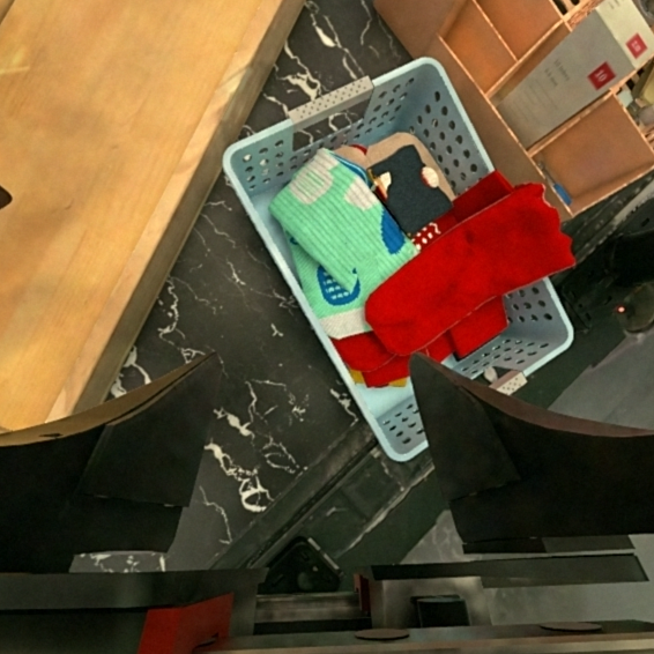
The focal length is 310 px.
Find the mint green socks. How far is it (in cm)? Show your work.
Pixel: (348, 250)
Opposite edges: (297, 271), (387, 212)
Apparent span = √((387 − 297)² + (271 − 212)²) = 108 px
Physical span ≈ 10.0 cm
Depth = focal length × physical span ÷ apparent span = 310 × 10.0 ÷ 108 = 28.7 cm
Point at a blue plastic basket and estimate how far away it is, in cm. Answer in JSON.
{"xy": [422, 82], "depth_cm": 28.5}
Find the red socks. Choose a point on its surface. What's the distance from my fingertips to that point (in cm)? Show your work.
Where the fingertips would meet: pixel (317, 349), depth ≈ 14.4 cm
Red socks: pixel (535, 243), depth ≈ 25.5 cm
Forward = object depth − fingertip depth = 25.5 − 14.4 = 11.1 cm
Right of the fingertips ≈ 17.6 cm
Down from the fingertips ≈ -7.9 cm
Distance = √(forward² + right² + down²) = √(11.1² + 17.6² + (-7.9)²) = 22.3 cm
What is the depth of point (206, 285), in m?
0.314
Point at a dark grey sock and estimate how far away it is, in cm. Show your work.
Pixel: (402, 181)
Opposite edges: (386, 157), (431, 223)
Apparent span = √((431 − 386)² + (223 − 157)²) = 80 px
Physical span ≈ 7.4 cm
Depth = focal length × physical span ÷ apparent span = 310 × 7.4 ÷ 80 = 28.7 cm
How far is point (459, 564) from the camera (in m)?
0.068
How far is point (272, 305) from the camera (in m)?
0.326
